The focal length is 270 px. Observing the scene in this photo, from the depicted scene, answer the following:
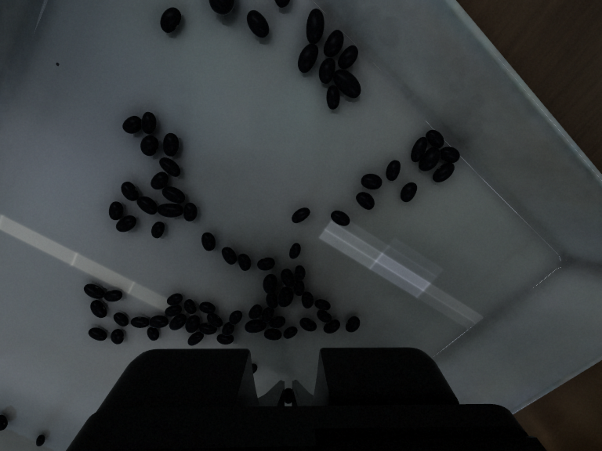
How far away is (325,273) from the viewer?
0.132 meters

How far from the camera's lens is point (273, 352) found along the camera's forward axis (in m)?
0.150

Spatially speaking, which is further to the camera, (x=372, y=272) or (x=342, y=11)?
(x=372, y=272)

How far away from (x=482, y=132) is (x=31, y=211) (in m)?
0.189

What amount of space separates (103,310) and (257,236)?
0.089 meters

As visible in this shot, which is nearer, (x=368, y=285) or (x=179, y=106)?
(x=179, y=106)

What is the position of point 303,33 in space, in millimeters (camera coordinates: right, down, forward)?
(1, -69, 99)

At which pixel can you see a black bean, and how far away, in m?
[331,48], 0.096 m

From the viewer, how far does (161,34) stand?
100 millimetres

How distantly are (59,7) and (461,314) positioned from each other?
211 mm

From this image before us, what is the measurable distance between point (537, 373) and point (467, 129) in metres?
0.107

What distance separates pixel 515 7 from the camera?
0.097m

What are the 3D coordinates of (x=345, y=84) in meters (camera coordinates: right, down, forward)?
(0.016, -0.051, 0.100)

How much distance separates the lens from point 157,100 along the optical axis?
0.352 feet

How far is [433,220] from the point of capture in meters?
0.122

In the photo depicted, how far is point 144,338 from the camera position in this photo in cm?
14.8

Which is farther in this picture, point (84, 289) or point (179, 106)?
point (84, 289)

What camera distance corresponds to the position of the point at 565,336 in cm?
11.6
